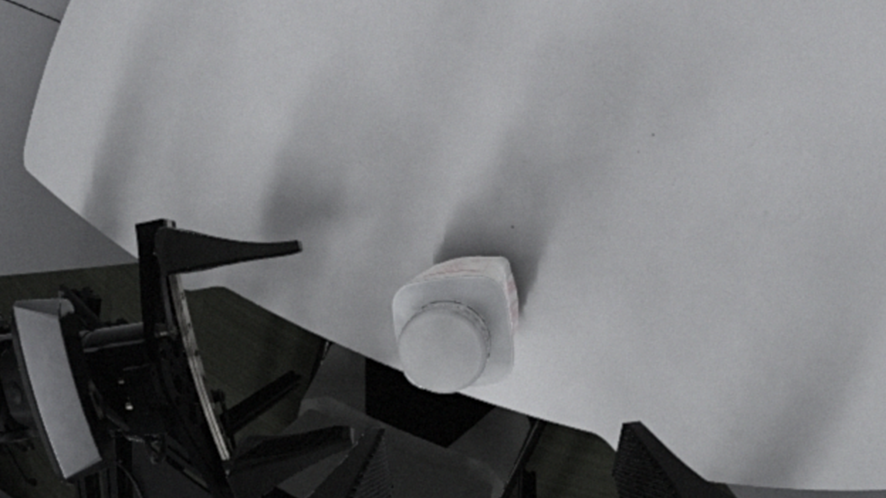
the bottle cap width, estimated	3.8 centimetres
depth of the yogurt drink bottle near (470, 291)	20.2 centimetres
